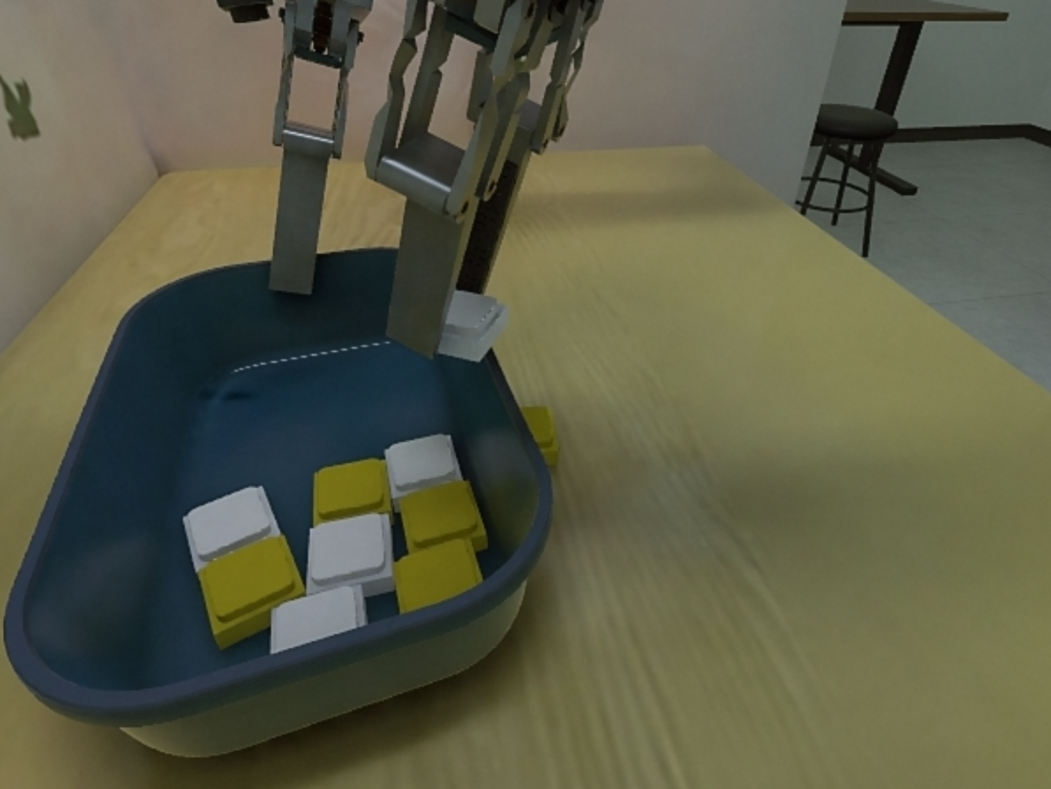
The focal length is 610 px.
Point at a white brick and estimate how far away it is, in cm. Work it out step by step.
Location: (331, 564)
Opposite edges: (308, 555), (392, 555)
Size in pixels = 392 - 308 = 84 px
True size ~ 3.1 cm
Depth = focal length * true size / size in pixels = 610 * 3.1 / 84 = 22.5 cm
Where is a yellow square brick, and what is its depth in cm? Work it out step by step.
Location: (257, 576)
Opposite edges: (235, 551), (266, 626)
Size in pixels = sqrt((266 - 235)**2 + (626 - 551)**2) = 81 px
True size ~ 3.1 cm
Depth = focal length * true size / size in pixels = 610 * 3.1 / 81 = 23.3 cm
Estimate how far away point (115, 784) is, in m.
0.18
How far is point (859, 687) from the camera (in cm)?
21.4
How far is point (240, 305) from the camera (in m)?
0.34
